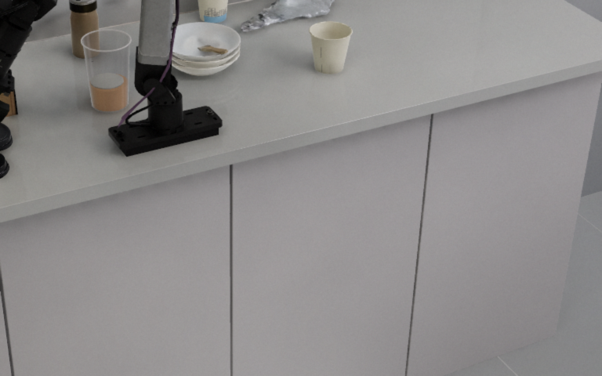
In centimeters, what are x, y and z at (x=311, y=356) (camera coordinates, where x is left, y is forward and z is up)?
(-2.3, 268.3, -37.3)

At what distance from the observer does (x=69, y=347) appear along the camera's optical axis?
233.3 cm

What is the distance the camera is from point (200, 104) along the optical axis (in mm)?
2312

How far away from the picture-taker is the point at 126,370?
2.436 meters

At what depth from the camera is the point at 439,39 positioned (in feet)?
8.481

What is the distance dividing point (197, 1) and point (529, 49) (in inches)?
28.64

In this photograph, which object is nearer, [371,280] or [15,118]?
[15,118]

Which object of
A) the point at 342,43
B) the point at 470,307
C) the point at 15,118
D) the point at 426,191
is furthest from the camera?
the point at 470,307

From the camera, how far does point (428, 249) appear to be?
269.7 centimetres

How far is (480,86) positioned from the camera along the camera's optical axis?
7.902 feet

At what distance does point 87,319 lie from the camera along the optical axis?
2.321m

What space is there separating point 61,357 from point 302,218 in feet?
1.802

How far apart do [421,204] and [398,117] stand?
34.1cm

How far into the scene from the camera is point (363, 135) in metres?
2.432

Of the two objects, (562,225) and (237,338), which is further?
(562,225)

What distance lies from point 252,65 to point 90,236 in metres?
0.500

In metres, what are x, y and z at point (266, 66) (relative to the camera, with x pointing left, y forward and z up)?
(0.069, 2.453, 0.245)
